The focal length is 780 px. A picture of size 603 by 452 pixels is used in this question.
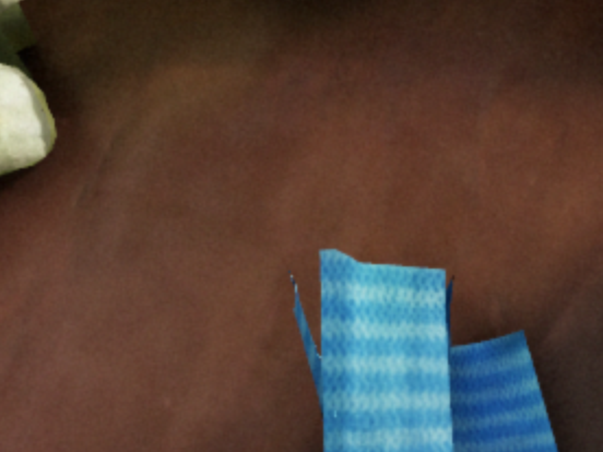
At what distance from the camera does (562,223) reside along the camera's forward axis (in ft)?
0.694

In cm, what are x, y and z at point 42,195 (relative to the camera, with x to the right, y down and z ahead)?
(-7.5, -0.8, 23.2)

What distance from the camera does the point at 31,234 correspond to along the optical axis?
226 millimetres

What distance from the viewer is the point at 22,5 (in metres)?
0.265

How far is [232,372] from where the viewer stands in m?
0.202

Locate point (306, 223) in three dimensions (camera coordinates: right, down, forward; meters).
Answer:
(0.002, 0.000, 0.219)

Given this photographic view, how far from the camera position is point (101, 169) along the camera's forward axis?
0.234m

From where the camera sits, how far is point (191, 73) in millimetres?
246

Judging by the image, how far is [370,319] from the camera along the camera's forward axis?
14.2cm

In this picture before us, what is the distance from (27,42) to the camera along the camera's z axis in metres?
0.252

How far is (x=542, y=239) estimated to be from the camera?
21.0cm

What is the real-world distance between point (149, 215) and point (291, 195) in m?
0.041

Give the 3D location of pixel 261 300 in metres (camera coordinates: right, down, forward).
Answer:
(-0.011, 0.020, 0.210)

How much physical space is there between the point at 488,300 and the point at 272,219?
0.063 m

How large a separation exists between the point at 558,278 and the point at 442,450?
8.7cm
